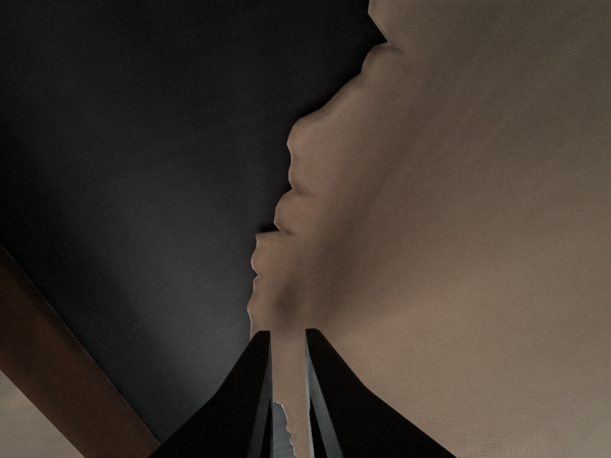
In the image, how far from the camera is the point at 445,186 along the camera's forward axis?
9.8 centimetres

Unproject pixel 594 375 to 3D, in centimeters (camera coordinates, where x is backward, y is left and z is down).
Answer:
(-13.3, -7.7, 3.9)

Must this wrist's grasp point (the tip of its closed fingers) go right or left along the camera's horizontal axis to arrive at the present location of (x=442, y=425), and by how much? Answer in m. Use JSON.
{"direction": "right", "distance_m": 0.043}

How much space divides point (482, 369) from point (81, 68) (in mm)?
116

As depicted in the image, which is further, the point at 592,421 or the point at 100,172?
the point at 592,421

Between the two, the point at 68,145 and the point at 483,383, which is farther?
the point at 483,383

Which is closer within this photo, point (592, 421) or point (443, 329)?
point (443, 329)

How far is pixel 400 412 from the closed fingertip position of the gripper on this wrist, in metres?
0.043

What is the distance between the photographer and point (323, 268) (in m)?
0.108

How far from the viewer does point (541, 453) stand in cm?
15.2

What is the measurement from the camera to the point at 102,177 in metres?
0.096

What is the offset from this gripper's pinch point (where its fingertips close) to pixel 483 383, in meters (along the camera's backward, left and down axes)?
(-0.016, -0.052, 0.013)

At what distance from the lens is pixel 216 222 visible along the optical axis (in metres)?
0.103

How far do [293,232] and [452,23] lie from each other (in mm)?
49

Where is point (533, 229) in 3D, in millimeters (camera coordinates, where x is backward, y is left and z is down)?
(-105, -48, 0)

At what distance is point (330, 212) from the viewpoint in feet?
0.330

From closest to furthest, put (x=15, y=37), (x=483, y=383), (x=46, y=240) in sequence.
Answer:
1. (x=15, y=37)
2. (x=46, y=240)
3. (x=483, y=383)

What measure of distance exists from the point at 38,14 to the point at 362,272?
78 millimetres

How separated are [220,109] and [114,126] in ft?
0.066

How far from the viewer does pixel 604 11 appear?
0.268 feet

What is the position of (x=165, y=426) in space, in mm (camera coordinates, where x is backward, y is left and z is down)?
(-140, 40, 57)

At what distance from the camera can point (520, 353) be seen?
0.416 ft

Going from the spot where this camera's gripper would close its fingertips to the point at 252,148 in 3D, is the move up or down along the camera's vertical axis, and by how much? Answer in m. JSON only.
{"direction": "up", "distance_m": 0.044}

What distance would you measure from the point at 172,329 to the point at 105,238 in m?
0.029

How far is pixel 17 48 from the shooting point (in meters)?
0.082

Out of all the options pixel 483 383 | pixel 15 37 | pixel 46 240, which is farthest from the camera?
pixel 483 383
